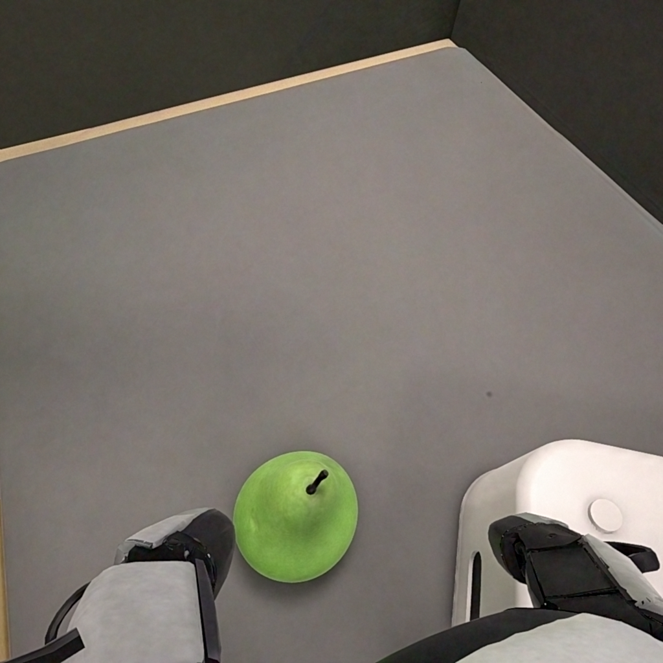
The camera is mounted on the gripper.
**Give the 3D distance separating the green pear at 314,492 and the surface at 434,9.**
1011 millimeters.

**I'd like the distance from the camera to the green pear at 314,492.**
222 millimeters.

**What is the true 3D distance from the surface at 113,41 to the surface at 17,413?**
689 millimeters.

**Compare the surface at 17,413 with the surface at 113,41: which one is closer to the camera?**
The surface at 17,413.

**Range to the surface at 4,280?**
401 millimeters.

**Quick check: how far is the surface at 551,81 from the surface at 4,280?**
793 millimeters.

**What's the range from the camera to the surface at 503,269?**
409 millimeters.

